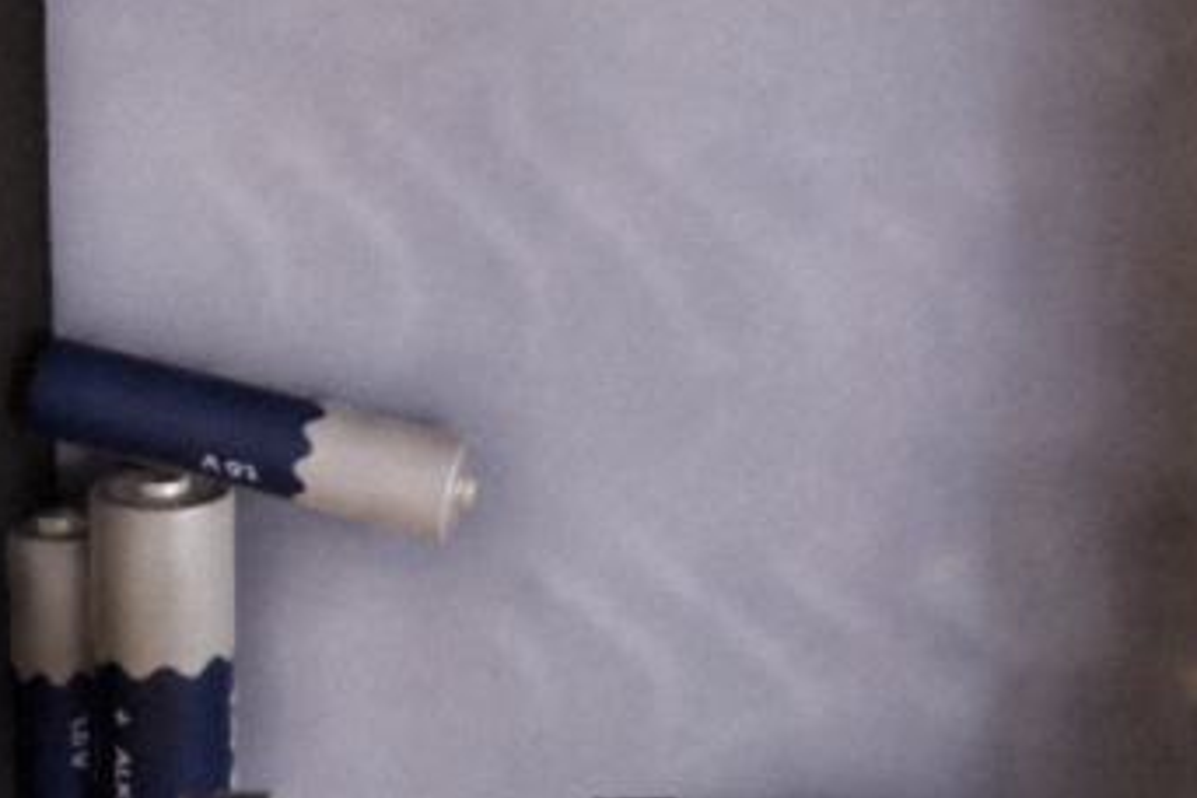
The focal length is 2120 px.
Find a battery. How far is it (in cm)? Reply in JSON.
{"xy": [75, 411], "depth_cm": 20.6}
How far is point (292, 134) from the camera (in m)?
0.21
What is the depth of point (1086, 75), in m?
0.19
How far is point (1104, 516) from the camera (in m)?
0.20
